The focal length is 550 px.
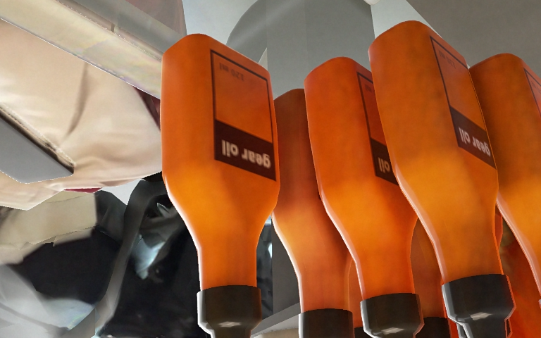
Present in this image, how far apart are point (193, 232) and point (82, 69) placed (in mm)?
332

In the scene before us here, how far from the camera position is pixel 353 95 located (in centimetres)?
25.8

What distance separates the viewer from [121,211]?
1502 millimetres

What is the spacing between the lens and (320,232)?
25.9cm

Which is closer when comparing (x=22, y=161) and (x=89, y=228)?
(x=22, y=161)

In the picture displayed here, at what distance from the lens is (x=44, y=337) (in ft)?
5.031

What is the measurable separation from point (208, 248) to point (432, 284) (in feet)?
0.408

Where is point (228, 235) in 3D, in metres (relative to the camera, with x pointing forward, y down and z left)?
(0.224, 0.027, 0.017)

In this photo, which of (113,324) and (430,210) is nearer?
(430,210)

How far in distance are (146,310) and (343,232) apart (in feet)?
3.378

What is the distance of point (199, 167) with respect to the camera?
0.223m

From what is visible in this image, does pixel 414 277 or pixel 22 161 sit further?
pixel 22 161

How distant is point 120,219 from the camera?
4.789ft

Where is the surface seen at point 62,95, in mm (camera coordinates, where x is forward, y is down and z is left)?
(527, -71, 200)

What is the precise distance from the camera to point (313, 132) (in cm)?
26.2

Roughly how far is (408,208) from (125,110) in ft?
1.275

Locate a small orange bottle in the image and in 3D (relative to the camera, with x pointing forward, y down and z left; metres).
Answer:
[415,72], at (0.234, -0.041, -0.062)

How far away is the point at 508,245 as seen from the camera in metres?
0.294
